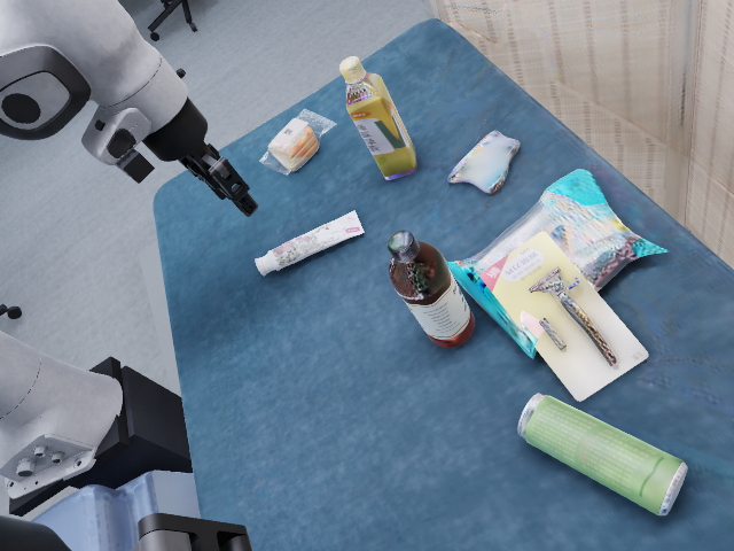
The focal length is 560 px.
1. Tell me the distance from the viewpoint to the white tube at [290, 249]. Measure in cm. Number only.
87.9
2. Camera distance of the bread at [290, 145] in cm? Number only.
100.0
3. Tell me the distance from the viewpoint to the yellow razor card pack at [536, 277]. Measure in cm. Number only.
65.5
4. Along the viewing direction, how far away is the dark bottle at [452, 326] in cm? Number only.
66.5
5. The teal plastic pack at [596, 235] — depth in cm? Number only.
65.2
6. Let me know the depth of the spot at [465, 225]. Measure in cm. Number only.
80.6
7. Checking: how far is the yellow razor card pack at [536, 277] from the dark bottle at [452, 326] in cm? Number only.
11.4
